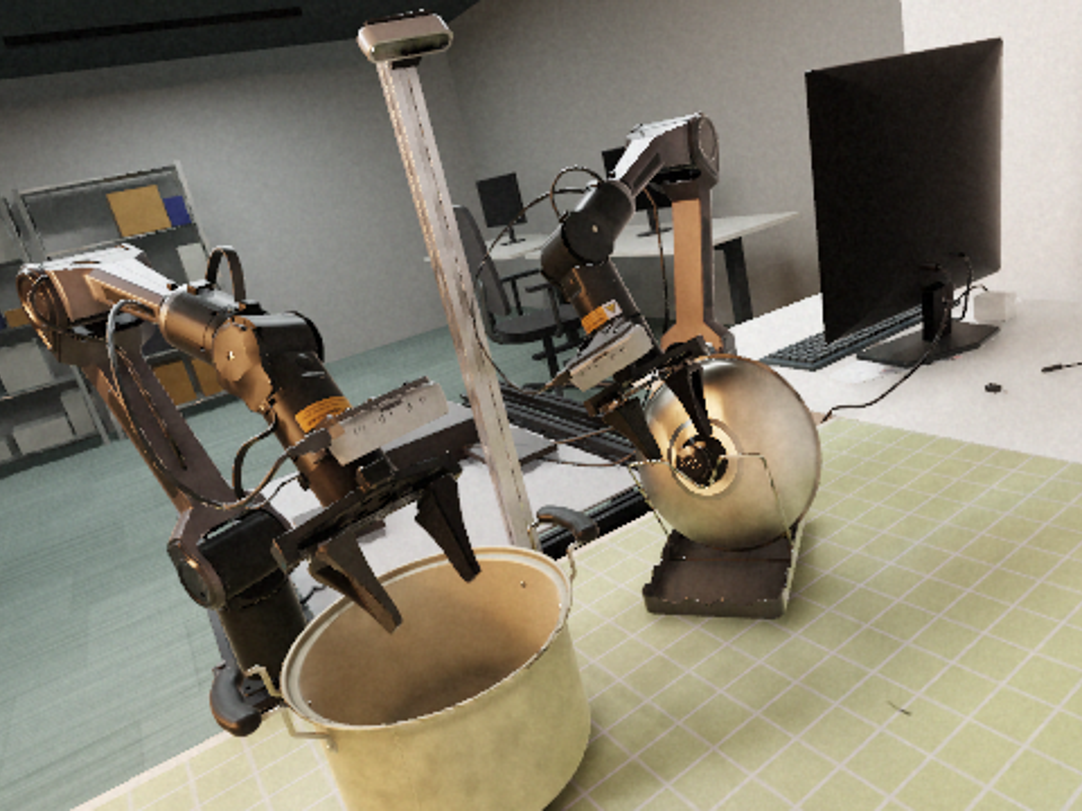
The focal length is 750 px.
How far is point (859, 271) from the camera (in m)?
1.223
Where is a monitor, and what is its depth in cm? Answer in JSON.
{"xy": [918, 179], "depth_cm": 124.3}
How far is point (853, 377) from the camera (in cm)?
126.8
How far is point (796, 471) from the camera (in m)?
0.740
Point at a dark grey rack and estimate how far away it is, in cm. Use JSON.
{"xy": [735, 589], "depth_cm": 75.1}
